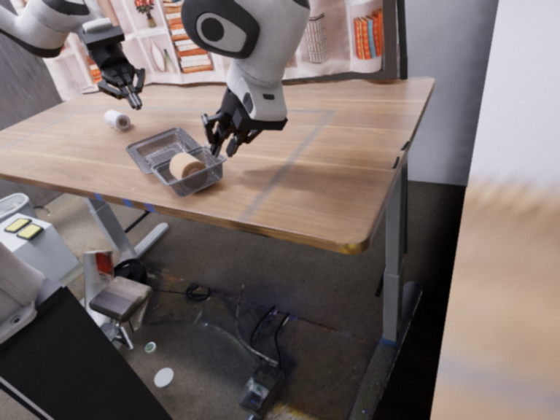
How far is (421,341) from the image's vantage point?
1.31 metres

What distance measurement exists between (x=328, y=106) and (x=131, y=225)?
166.7cm

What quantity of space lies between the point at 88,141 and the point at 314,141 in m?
0.73

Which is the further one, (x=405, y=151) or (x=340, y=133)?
(x=340, y=133)

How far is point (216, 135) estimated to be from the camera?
69.8 cm

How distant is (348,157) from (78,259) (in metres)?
1.90

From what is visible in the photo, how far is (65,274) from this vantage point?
77.46 inches

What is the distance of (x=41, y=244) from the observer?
1826mm

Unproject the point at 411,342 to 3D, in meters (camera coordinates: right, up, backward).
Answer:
(0.489, -0.492, -1.315)

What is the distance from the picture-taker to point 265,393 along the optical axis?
1.21 metres

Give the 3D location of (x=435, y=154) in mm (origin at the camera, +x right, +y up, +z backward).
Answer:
(866, 306, -1967)

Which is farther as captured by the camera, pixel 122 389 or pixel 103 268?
pixel 103 268

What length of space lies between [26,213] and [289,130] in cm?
191.8

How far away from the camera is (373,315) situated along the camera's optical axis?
1.43m

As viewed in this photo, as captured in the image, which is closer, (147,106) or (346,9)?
(346,9)

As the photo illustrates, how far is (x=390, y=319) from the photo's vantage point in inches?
48.08

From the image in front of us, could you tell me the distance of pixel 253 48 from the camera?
0.52 metres
